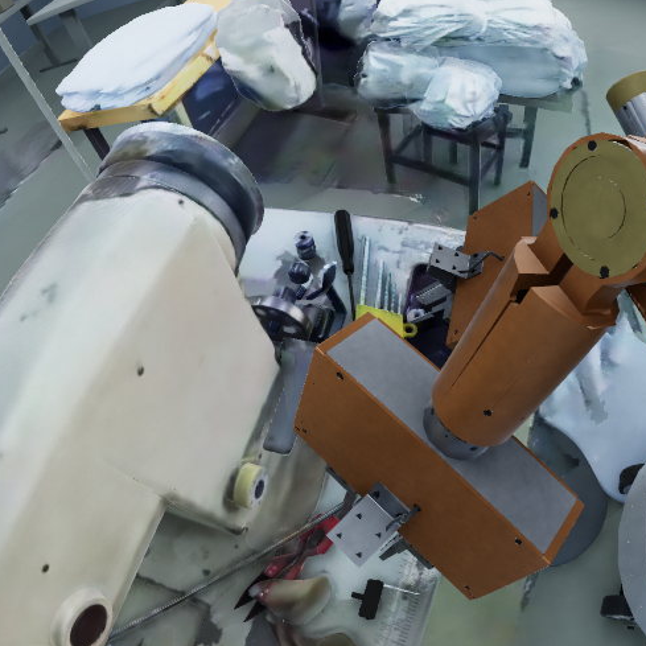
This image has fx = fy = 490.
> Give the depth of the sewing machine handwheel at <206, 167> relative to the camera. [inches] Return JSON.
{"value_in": 11.9}
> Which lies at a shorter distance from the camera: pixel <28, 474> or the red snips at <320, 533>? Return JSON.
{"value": "pixel <28, 474>"}
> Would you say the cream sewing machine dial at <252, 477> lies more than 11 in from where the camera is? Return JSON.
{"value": true}
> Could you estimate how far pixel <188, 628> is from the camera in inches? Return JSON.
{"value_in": 14.2}
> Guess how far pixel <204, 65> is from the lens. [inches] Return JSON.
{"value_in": 53.5}
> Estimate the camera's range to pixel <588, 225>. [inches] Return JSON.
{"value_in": 5.3}
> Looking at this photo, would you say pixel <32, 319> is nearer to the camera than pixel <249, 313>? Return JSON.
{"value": true}
